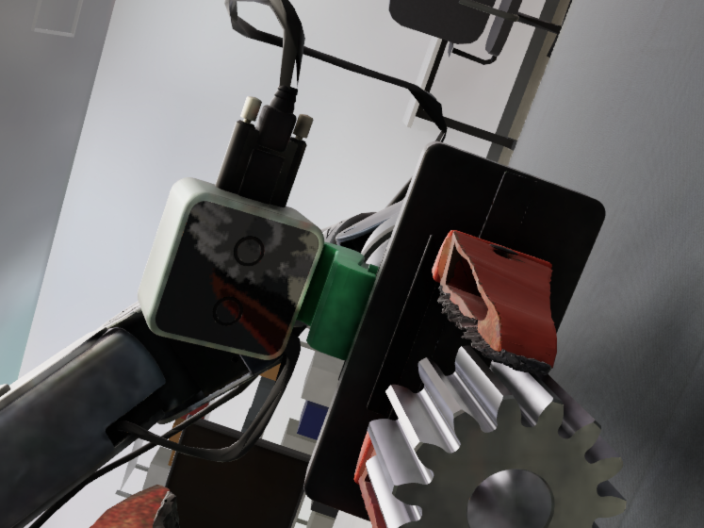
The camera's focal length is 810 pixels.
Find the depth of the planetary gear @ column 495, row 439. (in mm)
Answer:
138 millimetres
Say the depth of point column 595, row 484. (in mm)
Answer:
143 millimetres
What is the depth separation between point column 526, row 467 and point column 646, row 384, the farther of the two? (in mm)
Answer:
257 millimetres
